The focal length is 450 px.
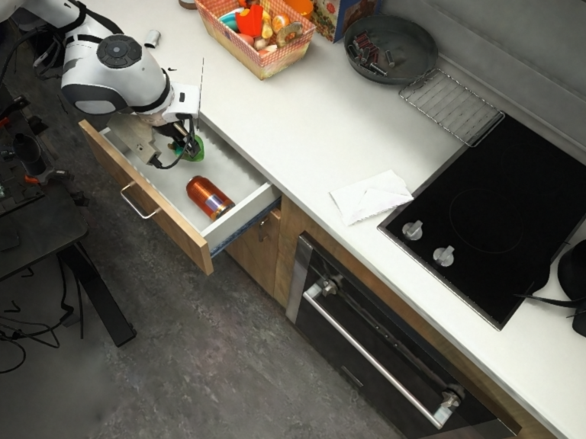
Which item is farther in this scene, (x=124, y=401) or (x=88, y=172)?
(x=88, y=172)

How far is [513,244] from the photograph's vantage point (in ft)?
3.00

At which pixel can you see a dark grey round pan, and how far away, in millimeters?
(406,52), 1193 millimeters

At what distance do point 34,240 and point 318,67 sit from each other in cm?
78.8

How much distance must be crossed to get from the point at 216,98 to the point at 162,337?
3.157ft

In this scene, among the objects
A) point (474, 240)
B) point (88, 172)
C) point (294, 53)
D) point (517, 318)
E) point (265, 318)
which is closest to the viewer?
point (517, 318)

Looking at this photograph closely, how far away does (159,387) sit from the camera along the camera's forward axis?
5.090 feet

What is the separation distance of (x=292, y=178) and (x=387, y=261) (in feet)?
0.88

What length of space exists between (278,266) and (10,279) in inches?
42.67

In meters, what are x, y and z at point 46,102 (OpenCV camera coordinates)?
(-1.178, -0.561, 2.156)

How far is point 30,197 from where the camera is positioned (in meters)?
1.04

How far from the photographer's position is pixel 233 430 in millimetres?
1499

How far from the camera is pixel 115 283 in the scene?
1727 millimetres

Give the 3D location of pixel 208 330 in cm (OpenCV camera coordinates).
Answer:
(-31.2, 41.2, 166.0)

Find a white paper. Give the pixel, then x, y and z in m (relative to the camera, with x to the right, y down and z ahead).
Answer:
(389, 193), at (0.205, -0.054, 0.947)

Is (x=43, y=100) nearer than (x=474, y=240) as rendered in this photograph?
No

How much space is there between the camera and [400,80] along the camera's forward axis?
3.600ft

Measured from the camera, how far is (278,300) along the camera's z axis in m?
1.61

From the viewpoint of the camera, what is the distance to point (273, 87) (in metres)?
1.10

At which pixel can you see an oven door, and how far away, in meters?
[380, 369], 1.063 meters
